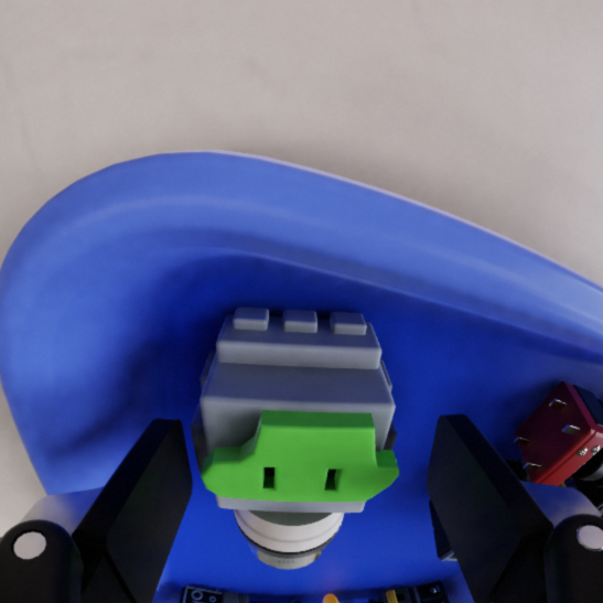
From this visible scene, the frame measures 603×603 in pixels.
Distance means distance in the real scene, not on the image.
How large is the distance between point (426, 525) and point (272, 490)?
0.344 feet

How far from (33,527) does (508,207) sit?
0.10 metres

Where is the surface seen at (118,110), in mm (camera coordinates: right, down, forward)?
(-37, -40, 58)

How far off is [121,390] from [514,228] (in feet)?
0.33

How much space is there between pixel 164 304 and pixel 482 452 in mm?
71

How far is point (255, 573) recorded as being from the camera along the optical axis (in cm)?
14.7

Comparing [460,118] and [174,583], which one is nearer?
[460,118]

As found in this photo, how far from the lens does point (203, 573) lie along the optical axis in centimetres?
15.0

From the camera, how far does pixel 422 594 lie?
0.508 feet

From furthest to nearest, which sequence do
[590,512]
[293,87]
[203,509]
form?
[203,509] > [293,87] > [590,512]

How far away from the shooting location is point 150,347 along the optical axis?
79mm

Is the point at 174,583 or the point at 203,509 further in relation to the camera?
the point at 174,583

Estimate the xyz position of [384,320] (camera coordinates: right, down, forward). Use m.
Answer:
(0.018, 0.004, 0.077)

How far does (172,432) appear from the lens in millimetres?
65

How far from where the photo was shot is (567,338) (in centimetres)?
4.9

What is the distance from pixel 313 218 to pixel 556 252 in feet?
0.24

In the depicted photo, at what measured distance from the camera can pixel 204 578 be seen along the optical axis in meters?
0.15

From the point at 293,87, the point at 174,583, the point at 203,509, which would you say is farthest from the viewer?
the point at 174,583

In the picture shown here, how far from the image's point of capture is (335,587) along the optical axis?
15.9 centimetres

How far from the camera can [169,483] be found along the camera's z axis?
0.06 meters

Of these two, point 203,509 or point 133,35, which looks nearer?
point 133,35

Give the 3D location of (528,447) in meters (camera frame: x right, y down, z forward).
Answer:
(0.071, 0.044, 0.087)
